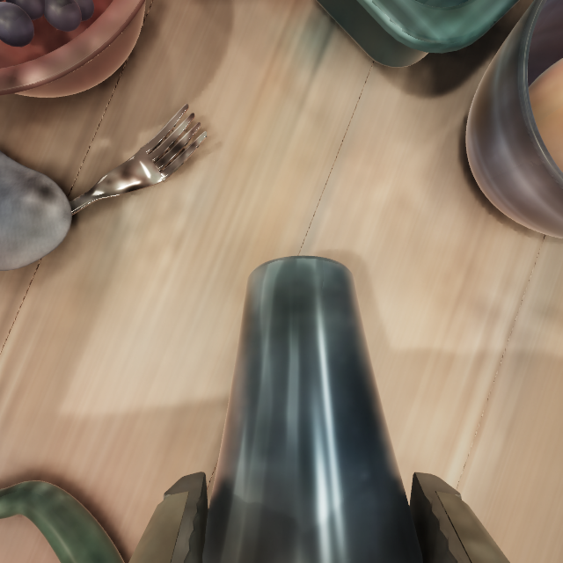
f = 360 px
How far do the fingertips need to slide left or right to match up with the metal utensil (centimetres)? Answer in a sentence. In the left-right direction, the metal utensil is displaced from the claw by 11.3 centimetres to the left.
Teleop check — nudging the hand 20 centimetres forward, would it still be short of the metal utensil? Return a boolean. false
